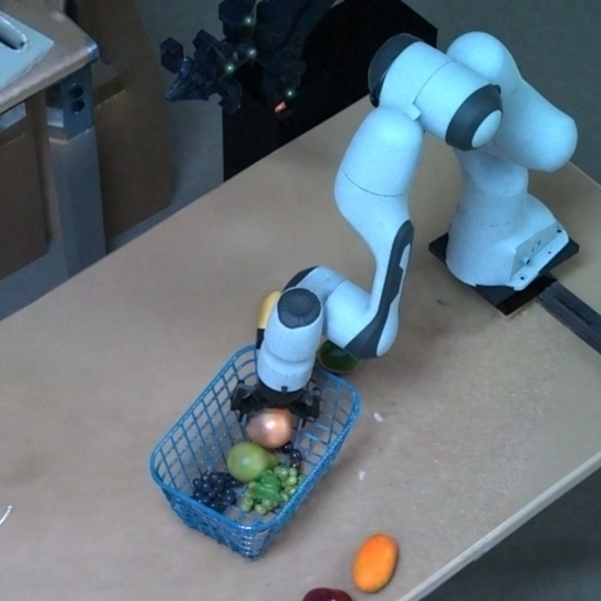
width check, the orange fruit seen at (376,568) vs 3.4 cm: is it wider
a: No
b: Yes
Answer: b
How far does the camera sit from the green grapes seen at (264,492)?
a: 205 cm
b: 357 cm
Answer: b
